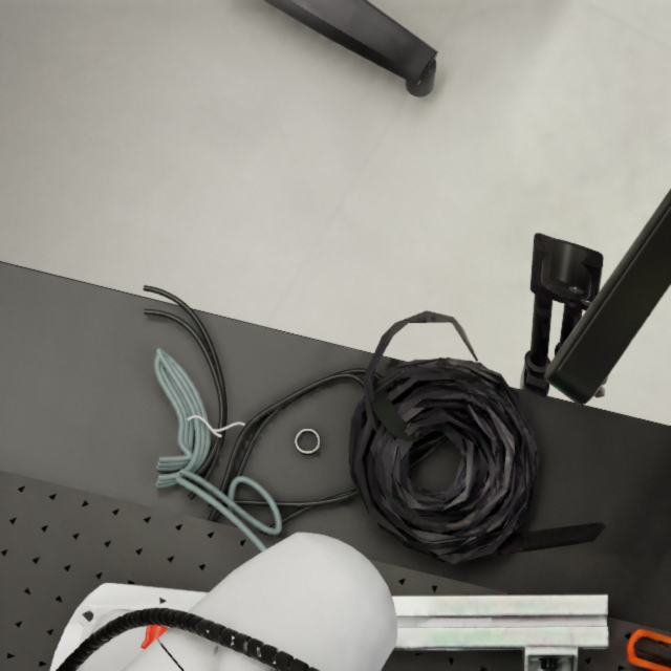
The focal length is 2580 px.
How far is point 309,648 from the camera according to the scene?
150.5 cm

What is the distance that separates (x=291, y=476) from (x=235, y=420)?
63 millimetres

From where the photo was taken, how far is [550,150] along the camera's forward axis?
281.6cm

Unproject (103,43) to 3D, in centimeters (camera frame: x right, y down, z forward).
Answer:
(-25.7, -32.3, 285.2)

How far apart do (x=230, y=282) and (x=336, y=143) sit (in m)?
0.194

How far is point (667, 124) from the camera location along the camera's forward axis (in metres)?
2.818

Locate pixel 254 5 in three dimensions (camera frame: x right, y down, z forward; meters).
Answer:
(-0.090, -0.366, 2.856)

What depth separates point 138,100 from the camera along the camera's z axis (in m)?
2.839

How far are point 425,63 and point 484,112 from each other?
0.120 metres

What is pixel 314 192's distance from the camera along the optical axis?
2.815 meters

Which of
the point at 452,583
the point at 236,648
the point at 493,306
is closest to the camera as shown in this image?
the point at 236,648

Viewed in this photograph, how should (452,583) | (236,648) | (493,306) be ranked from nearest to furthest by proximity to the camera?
(236,648)
(452,583)
(493,306)

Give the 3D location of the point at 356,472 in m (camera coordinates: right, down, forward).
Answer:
(0.016, 0.104, 1.964)

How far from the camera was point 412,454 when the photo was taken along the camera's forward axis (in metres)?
1.998

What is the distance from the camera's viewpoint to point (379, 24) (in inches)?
108.07

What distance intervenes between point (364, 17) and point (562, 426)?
85.6 centimetres

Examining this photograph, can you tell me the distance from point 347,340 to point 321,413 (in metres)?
0.770

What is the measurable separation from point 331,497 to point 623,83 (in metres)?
0.976

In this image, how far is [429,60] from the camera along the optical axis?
8.989 ft

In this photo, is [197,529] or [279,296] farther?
[279,296]

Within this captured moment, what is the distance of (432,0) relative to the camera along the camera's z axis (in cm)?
285.1
